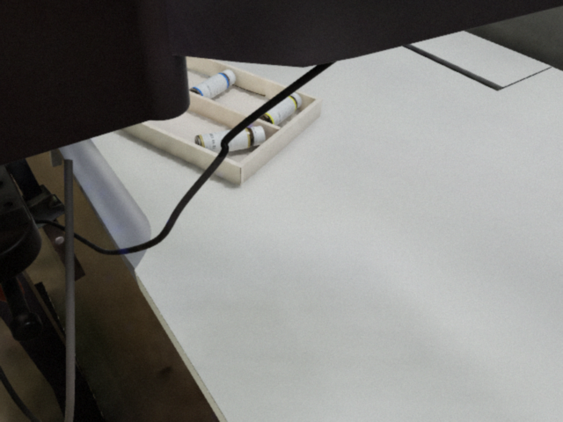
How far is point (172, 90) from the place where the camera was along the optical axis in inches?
7.42

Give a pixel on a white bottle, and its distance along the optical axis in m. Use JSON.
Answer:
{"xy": [206, 89], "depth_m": 0.548}

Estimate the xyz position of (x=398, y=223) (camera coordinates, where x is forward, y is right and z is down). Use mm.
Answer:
(420, 118, 13)

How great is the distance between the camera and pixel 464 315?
0.35 metres

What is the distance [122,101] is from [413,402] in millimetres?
265

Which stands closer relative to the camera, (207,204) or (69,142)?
(69,142)

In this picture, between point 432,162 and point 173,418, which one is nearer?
point 432,162

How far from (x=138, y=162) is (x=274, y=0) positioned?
0.34m

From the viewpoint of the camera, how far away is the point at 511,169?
501mm

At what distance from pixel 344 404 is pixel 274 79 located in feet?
1.58

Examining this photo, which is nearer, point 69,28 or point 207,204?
point 69,28

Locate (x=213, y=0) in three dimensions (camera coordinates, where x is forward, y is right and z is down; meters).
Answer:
(0.163, -0.027, -0.082)

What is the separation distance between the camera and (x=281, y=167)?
47.5cm

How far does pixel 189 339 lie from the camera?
314 millimetres

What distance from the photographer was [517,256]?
1.305ft

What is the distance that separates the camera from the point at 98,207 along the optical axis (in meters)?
0.42

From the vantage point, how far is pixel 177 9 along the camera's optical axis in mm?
165

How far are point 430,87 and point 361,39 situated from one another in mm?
524
